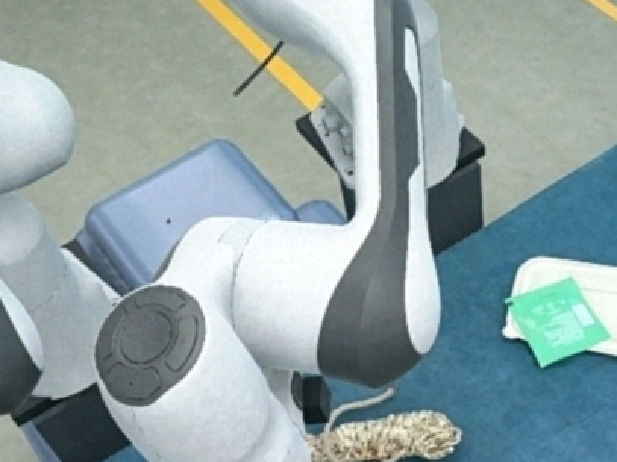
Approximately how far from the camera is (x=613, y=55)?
255.5cm

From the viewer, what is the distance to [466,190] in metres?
1.396

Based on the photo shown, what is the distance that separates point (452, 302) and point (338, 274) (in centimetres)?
63.6

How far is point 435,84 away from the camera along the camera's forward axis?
126.5cm

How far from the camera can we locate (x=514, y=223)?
4.274 feet

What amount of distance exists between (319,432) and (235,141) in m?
1.485

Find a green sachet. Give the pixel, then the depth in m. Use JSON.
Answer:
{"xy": [563, 327], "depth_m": 1.176}

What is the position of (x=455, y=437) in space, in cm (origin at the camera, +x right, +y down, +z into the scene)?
(15.3, 21.5, 108.2)

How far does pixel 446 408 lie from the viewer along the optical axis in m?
1.150

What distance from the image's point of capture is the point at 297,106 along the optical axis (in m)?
2.610

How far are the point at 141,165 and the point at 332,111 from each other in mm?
1239

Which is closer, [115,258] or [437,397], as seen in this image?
[437,397]

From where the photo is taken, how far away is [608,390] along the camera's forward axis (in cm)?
113.0

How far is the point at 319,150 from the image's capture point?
4.690 feet

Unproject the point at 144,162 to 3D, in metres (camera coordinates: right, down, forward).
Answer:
(-0.386, -0.160, 2.567)

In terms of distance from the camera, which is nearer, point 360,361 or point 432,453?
point 360,361
